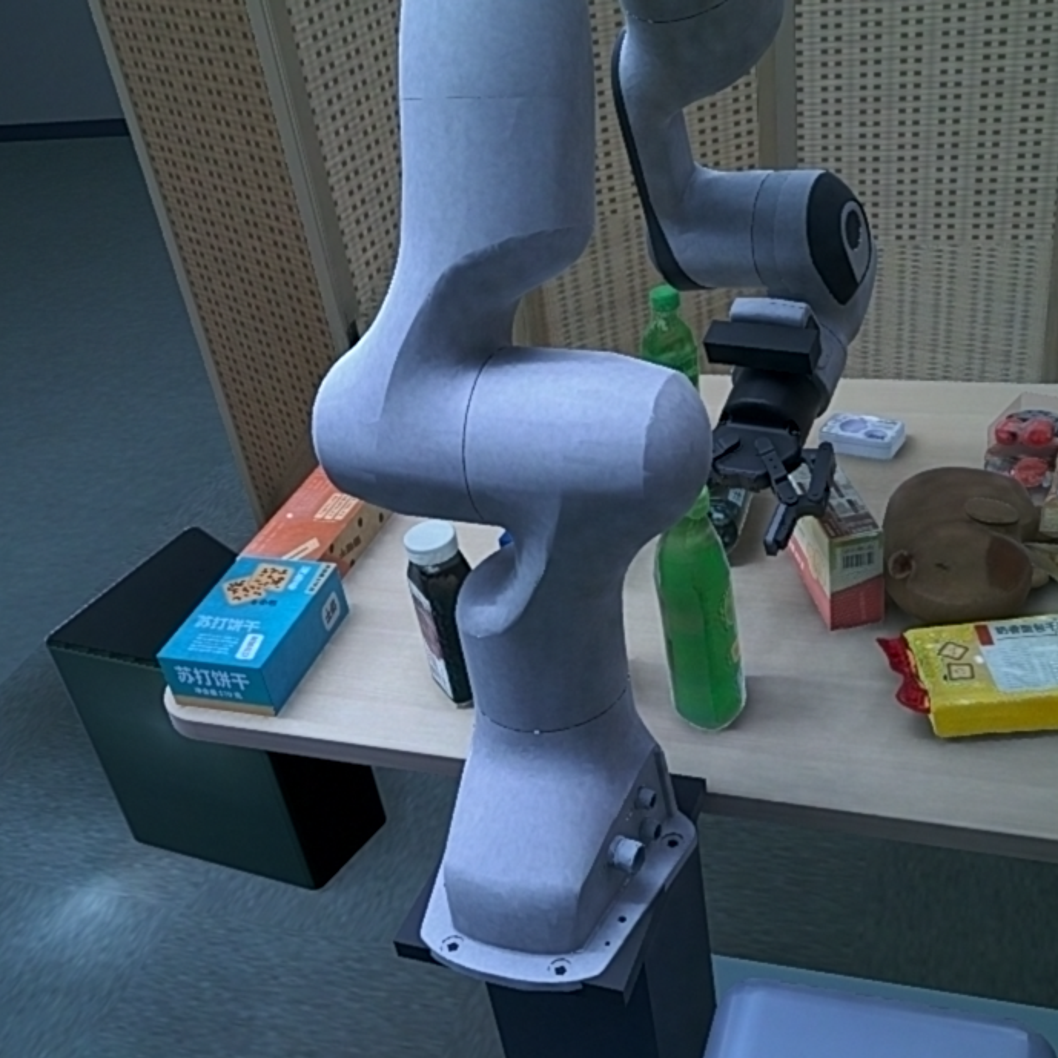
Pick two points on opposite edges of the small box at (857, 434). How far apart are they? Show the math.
True size ≈ 9.0 cm
Edge pixels: (818, 430), (904, 441)
Size in the image = √((904 - 818)² + (441 - 430)²) = 87 px
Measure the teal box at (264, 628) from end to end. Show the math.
True size ≈ 17.8 cm
Edge pixels: (198, 707), (321, 562)
Size in the image = √((321 - 198)² + (707 - 562)²) = 190 px
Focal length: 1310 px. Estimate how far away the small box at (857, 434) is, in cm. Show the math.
Depth = focal length × true size / size in the image = 1310 × 9.0 / 87 = 135.5 cm
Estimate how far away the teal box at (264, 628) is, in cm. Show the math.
Depth = focal length × true size / size in the image = 1310 × 17.8 / 190 = 122.7 cm
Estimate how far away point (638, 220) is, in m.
2.19
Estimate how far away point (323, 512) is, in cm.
135.4
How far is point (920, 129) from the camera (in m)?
2.10
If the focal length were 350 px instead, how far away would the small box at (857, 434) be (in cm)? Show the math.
Depth = focal length × true size / size in the image = 350 × 9.0 / 87 = 36.2 cm
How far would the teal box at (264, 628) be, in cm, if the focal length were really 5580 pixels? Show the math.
Depth = focal length × true size / size in the image = 5580 × 17.8 / 190 = 522.8 cm
